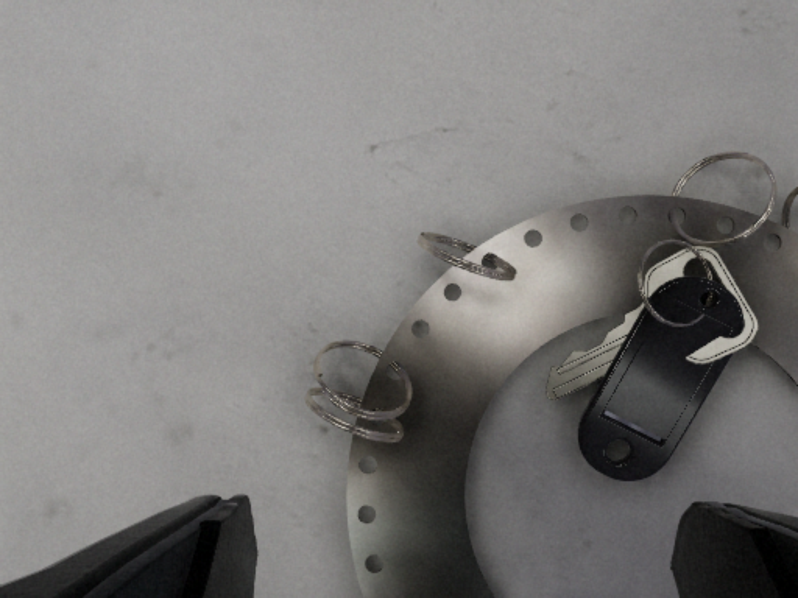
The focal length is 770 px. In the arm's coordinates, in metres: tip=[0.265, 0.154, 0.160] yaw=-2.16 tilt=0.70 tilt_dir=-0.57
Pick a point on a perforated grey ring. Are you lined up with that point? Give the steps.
Perforated grey ring: at (532, 312)
Spot straight below the gripper: (442, 415)
Error right in the picture ≈ 0.021 m
Error up in the picture ≈ 0.024 m
Picture right, in the arm's axes = (cos(yaw), sin(yaw)) = (cos(-2.16), sin(-2.16)) = (-0.556, -0.831)
Picture up, in the arm's axes = (-sin(yaw), cos(yaw)) = (0.831, -0.556)
Move = error right * picture right + error up * picture up = 0.021 * (-0.556, -0.831) + 0.024 * (0.831, -0.556) = (0.008, -0.031) m
New position = tip + move = (0.265, 0.154) + (0.008, -0.031) = (0.273, 0.123) m
Length of the move = sqrt(0.008^2 + (-0.031)^2) = 0.032 m
Lined up (within 0.02 m)? 0.032 >= 0.02, so no
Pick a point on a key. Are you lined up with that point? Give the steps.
Key: at (678, 340)
Spot straight below the gripper: (442, 415)
Error right in the picture ≈ 0.053 m
Error up in the picture ≈ 0.018 m
Picture right, in the arm's axes = (cos(yaw), sin(yaw)) = (cos(-2.16), sin(-2.16)) = (-0.556, -0.831)
Picture up, in the arm's axes = (-sin(yaw), cos(yaw)) = (0.831, -0.556)
Move = error right * picture right + error up * picture up = 0.053 * (-0.556, -0.831) + 0.018 * (0.831, -0.556) = (-0.015, -0.054) m
New position = tip + move = (0.265, 0.154) + (-0.015, -0.054) = (0.250, 0.100) m
Length of the move = sqrt((-0.015)^2 + (-0.054)^2) = 0.056 m
Lined up (within 0.02 m)? 0.056 >= 0.02, so no
